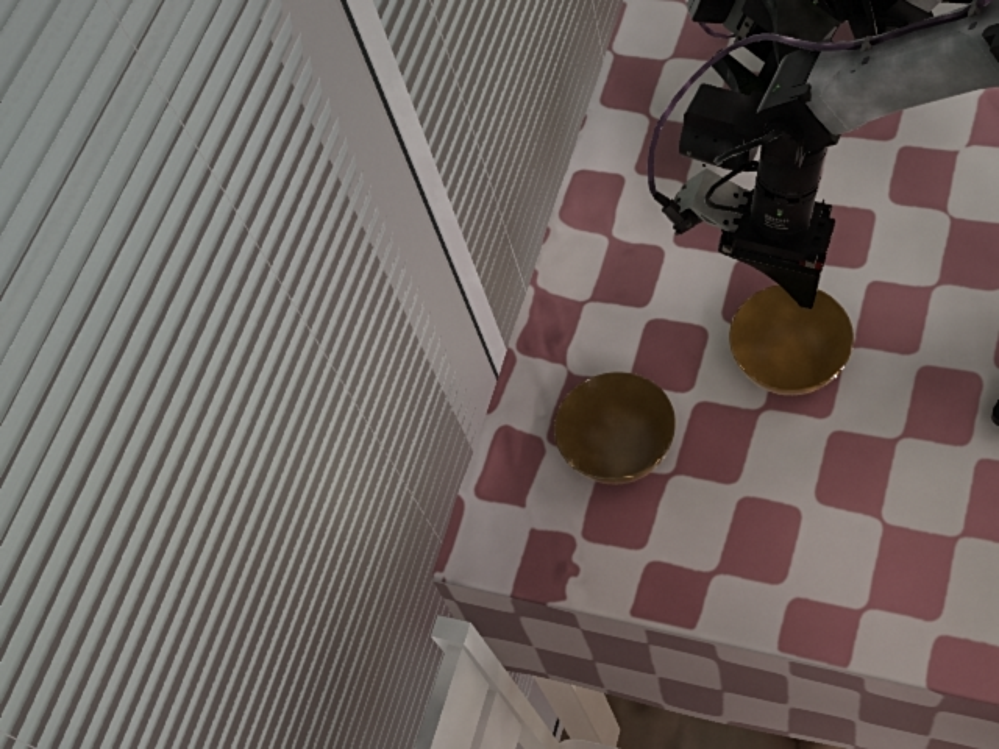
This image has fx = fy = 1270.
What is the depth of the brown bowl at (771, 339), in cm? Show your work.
Actual span: about 12.0 cm
Edge pixels: (729, 340), (853, 340)
Span in pixels = 853 - 729 = 124 px
Depth = focal length * actual span / span in pixels = 1270 * 12.0 / 124 = 122.9 cm
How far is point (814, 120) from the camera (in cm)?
105.2
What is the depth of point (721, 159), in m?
1.091
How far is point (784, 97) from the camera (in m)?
1.055
